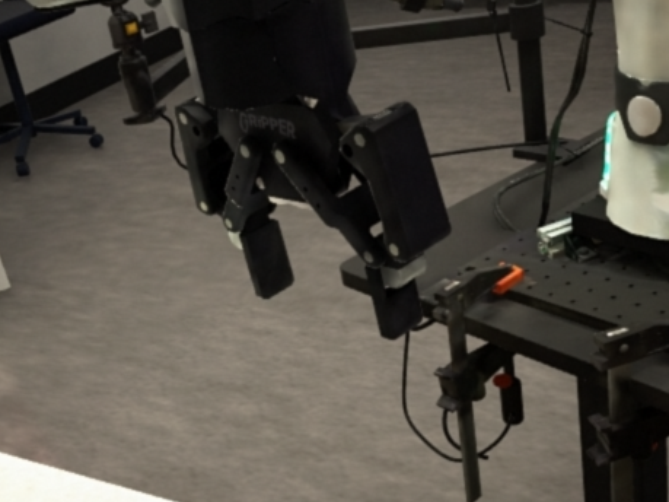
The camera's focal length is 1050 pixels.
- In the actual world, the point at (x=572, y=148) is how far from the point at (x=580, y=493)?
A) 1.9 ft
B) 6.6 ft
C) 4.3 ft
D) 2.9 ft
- D
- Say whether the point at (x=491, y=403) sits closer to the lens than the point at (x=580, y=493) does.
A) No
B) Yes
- A
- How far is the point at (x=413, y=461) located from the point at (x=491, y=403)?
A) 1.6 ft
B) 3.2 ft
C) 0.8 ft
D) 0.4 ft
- C
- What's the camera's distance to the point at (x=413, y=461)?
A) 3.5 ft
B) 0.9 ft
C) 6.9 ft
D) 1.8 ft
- C
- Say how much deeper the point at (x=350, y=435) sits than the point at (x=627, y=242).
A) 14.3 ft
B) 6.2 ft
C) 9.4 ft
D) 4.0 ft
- D
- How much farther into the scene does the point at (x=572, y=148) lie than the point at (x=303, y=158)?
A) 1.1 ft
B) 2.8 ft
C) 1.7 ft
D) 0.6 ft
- B
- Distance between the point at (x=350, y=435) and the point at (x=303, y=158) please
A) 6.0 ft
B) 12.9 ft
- A
